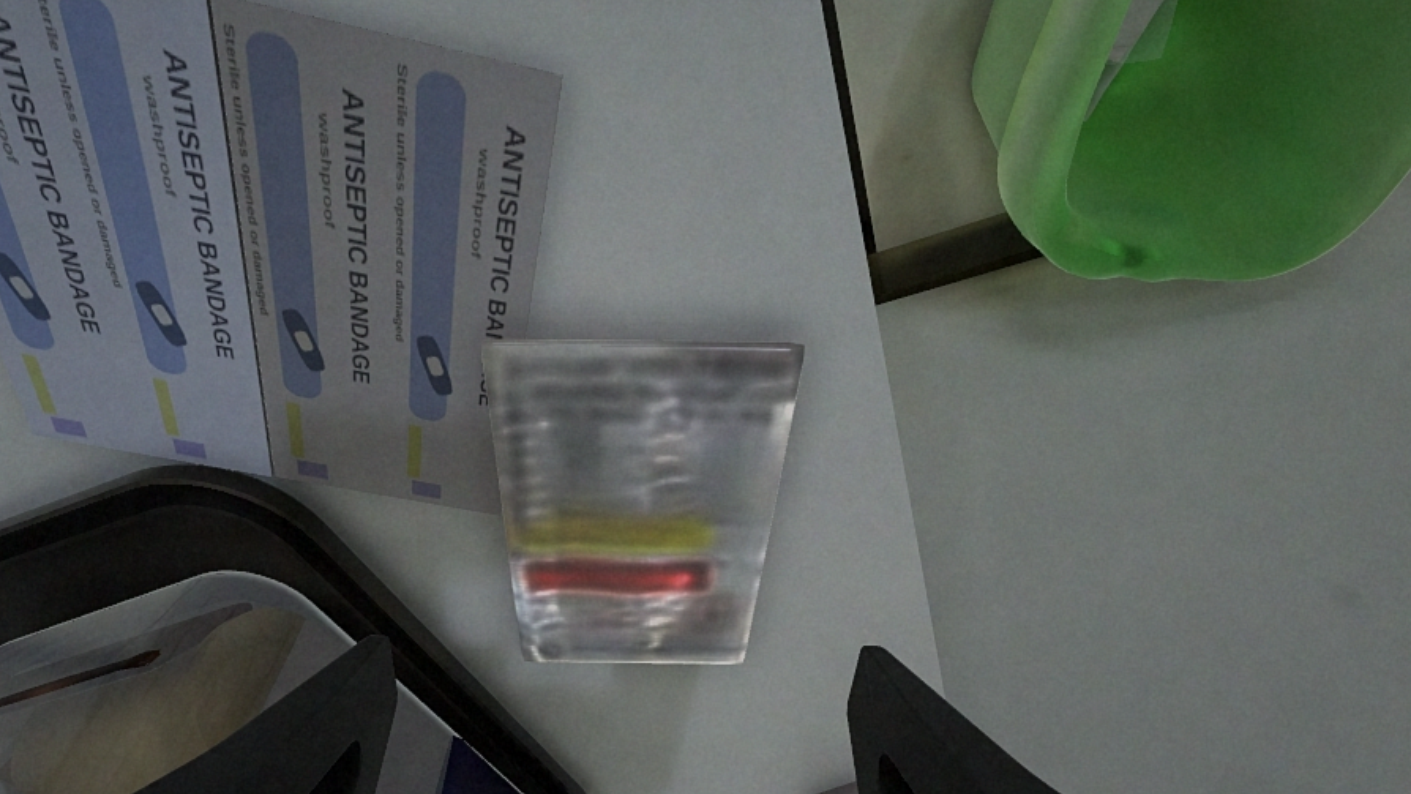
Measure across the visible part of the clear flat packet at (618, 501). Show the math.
Actual span ≈ 5.5 cm
Edges: (502, 500), (774, 503)
Apparent span = √((774 - 502)² + (503 - 500)²) = 272 px
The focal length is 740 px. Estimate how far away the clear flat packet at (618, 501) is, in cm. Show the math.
Distance = focal length · actual span / apparent span = 740 · 5.5 / 272 = 15.0 cm
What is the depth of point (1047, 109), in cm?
48.5
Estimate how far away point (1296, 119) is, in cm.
54.6
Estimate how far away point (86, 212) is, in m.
0.117
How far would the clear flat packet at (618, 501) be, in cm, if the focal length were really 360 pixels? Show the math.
Distance = focal length · actual span / apparent span = 360 · 5.5 / 272 = 7.3 cm
